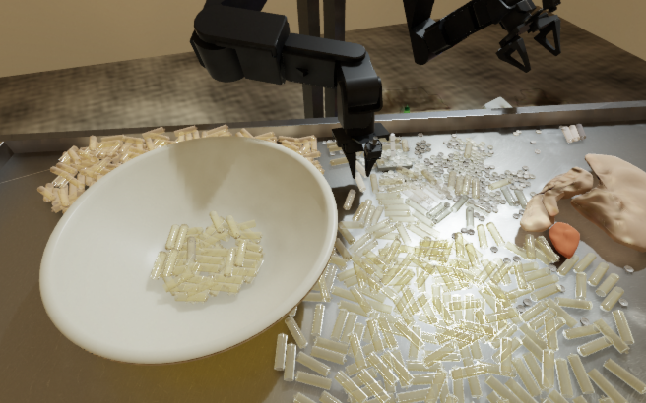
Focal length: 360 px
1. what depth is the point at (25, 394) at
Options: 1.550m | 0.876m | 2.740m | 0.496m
0.496m
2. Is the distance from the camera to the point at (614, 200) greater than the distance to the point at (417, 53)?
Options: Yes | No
No
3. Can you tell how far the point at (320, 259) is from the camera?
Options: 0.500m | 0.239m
0.500m
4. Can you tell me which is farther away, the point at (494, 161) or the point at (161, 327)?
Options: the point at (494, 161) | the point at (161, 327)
the point at (494, 161)
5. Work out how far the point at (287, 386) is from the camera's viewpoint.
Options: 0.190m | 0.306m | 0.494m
0.494m
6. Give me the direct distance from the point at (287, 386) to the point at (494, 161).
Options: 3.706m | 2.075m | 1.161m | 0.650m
0.650m
